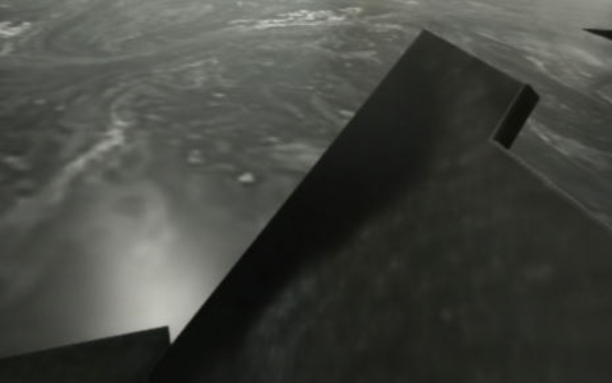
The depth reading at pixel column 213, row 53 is 30.7 centimeters.
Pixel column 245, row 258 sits 9.4 centimeters from the camera.
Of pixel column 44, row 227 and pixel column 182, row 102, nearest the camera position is pixel column 44, row 227.
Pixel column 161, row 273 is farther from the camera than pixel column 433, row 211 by 7.2 centimeters.
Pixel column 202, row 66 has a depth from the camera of 28.3 centimeters.
